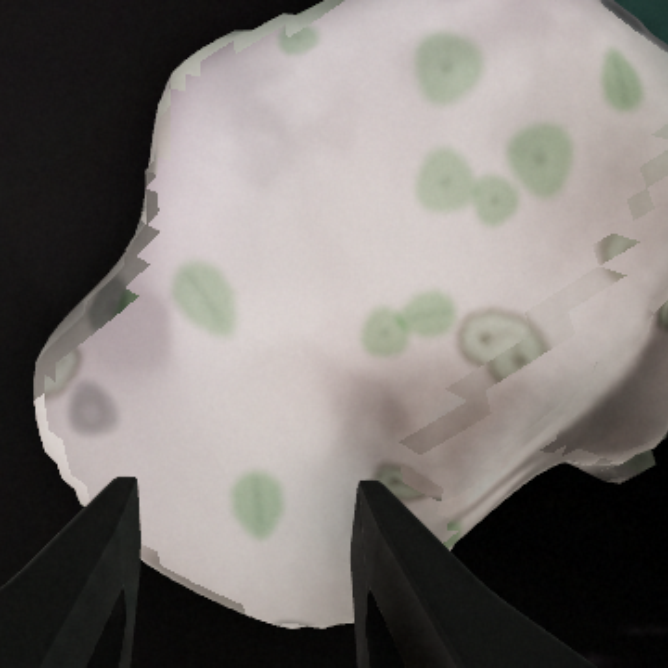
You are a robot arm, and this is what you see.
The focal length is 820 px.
L/R offset from the jaws to the point at [505, 166]: right 0.064 m
the point at [128, 115] vs the point at [218, 271] gripper proximity: the point at [218, 271]
the point at [505, 166] offset above or below gripper aim (wrist camera): up 0.012 m
distance camera to the point at [505, 166]: 0.207 m
